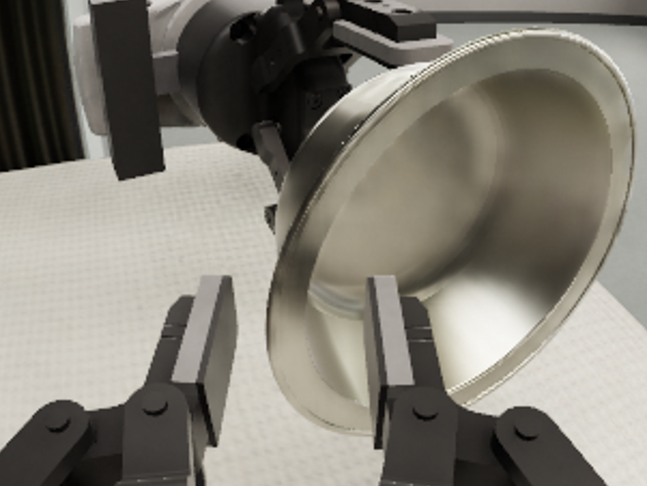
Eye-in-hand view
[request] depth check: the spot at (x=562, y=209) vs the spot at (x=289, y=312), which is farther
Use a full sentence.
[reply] Between the spot at (x=562, y=209) and the spot at (x=289, y=312), the one lying at greater depth is the spot at (x=562, y=209).
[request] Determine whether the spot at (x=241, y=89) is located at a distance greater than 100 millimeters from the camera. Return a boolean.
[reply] true
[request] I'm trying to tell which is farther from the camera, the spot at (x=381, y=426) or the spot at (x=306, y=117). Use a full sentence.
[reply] Between the spot at (x=381, y=426) and the spot at (x=306, y=117), the object deeper in the scene is the spot at (x=306, y=117).
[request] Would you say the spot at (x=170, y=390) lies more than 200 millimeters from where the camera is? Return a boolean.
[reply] false
